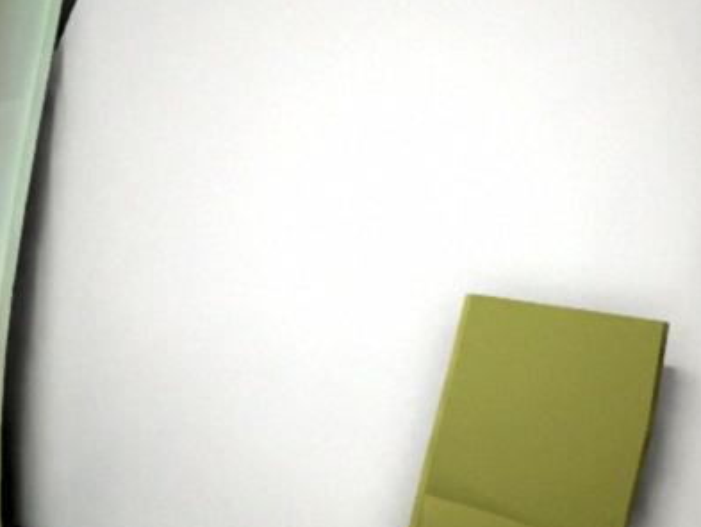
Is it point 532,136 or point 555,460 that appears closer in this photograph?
point 555,460

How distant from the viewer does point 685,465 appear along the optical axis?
4.36 inches

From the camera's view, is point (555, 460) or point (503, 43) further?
point (503, 43)

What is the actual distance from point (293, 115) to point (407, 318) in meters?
0.043

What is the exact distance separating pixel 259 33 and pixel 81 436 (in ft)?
0.253

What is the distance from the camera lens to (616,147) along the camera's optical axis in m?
0.124

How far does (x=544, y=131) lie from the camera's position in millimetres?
128

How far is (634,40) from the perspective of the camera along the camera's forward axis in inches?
5.05

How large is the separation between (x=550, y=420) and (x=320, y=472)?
38 mm

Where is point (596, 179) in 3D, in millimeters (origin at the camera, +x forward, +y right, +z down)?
(124, 41, -14)

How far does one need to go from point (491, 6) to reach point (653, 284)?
0.190 ft

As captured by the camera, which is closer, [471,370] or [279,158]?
[471,370]

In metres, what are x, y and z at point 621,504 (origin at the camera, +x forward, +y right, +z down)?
(0.104, 0.038, 0.034)

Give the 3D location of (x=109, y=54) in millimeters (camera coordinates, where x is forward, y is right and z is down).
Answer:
(148, -44, -39)

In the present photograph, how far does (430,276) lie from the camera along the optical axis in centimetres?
12.6

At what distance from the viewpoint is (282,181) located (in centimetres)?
13.5

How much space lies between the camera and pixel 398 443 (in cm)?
12.0

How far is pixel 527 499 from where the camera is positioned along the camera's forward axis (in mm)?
107

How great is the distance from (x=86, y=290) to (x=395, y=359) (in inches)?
2.19

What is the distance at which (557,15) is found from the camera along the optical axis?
0.434ft

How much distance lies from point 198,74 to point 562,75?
0.217ft
